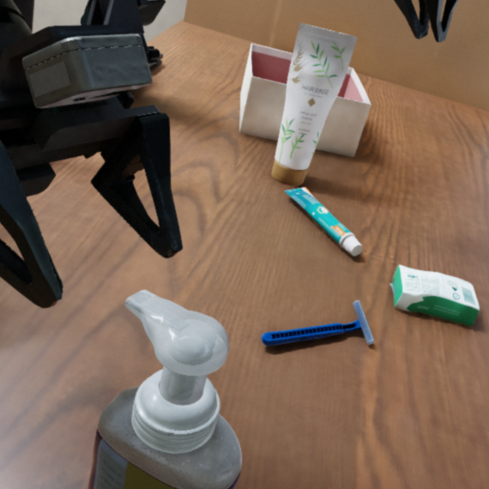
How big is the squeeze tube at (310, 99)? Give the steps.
Actual span ≈ 18.5 cm
Endpoints: (293, 168), (328, 30)
Span in the image = √((328 − 293)² + (168 − 30)²) = 142 px
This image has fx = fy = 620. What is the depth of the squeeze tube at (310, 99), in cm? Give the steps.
Depth = focal length × actual span ÷ span in the image = 620 × 18.5 ÷ 142 = 80.8 cm
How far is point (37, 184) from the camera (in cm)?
35.0
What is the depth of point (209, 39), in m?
1.381
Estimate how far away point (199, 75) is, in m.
1.148
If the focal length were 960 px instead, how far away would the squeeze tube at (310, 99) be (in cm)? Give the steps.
Depth = focal length × actual span ÷ span in the image = 960 × 18.5 ÷ 142 = 125.1 cm
